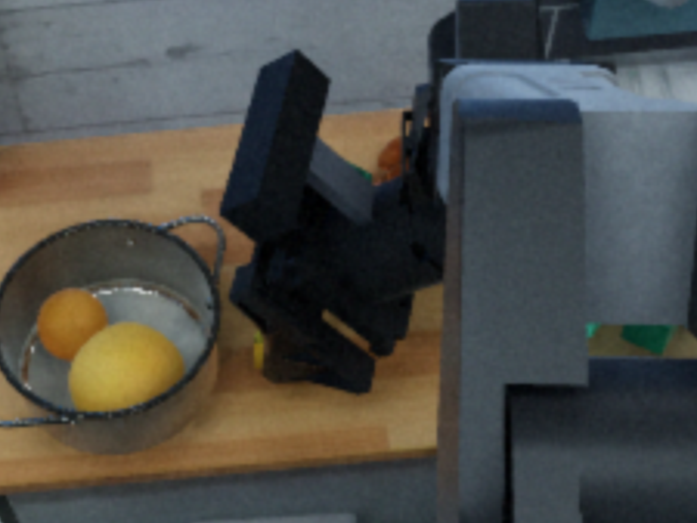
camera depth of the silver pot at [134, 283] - 30.9 in
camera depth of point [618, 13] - 32.2 in
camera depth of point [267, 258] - 25.3 in
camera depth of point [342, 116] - 34.2 in
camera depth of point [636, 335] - 34.7 in
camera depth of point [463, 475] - 11.6 in
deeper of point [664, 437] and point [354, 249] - Point [354, 249]
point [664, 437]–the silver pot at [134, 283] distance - 20.8 in
